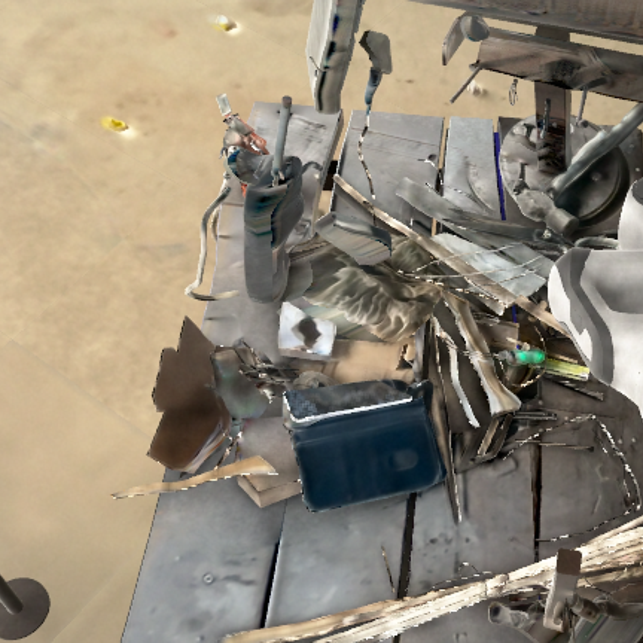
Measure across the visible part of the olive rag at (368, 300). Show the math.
Actual size ~ 19.9 cm
Opposite edges: (288, 268), (422, 323)
Apparent size = sqrt((422 - 288)**2 + (323 - 268)**2) = 145 px
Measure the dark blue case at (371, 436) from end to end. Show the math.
Actual size ~ 18.0 cm
Opposite edges: (295, 453), (431, 424)
Apparent size = sqrt((431 - 295)**2 + (453 - 424)**2) = 139 px
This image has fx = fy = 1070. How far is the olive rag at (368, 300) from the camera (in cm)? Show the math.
Distance from the camera = focal length * actual size / apparent size = 1070 * 19.9 / 145 = 146.8 cm
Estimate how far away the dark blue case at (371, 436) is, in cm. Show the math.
Distance from the camera = focal length * actual size / apparent size = 1070 * 18.0 / 139 = 138.6 cm
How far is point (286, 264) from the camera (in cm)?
146.7
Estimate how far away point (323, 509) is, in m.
1.270
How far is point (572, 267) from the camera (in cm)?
120.5
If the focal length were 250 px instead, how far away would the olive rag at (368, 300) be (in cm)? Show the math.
Distance from the camera = focal length * actual size / apparent size = 250 * 19.9 / 145 = 34.3 cm
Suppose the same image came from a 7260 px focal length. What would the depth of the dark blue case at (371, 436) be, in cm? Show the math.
Distance from the camera = focal length * actual size / apparent size = 7260 * 18.0 / 139 = 940.1 cm
